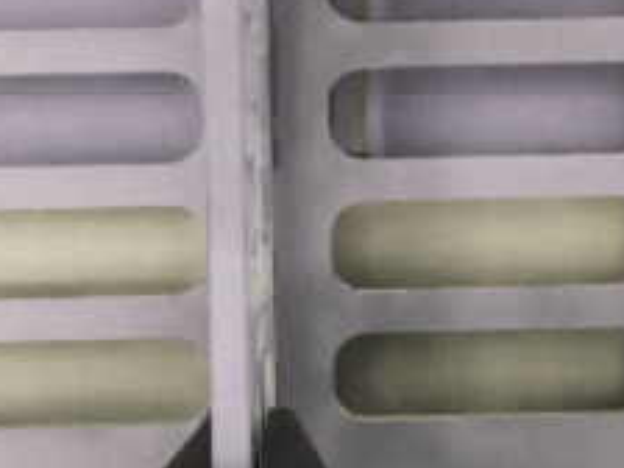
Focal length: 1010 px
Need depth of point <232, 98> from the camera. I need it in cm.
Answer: approx. 9.2 cm
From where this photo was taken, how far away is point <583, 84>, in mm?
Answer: approx. 188 mm
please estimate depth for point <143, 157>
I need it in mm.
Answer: approx. 186 mm
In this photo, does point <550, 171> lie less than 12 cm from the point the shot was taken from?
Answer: no
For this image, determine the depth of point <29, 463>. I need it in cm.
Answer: approx. 17.7 cm
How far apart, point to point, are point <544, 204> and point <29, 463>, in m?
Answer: approx. 0.105 m
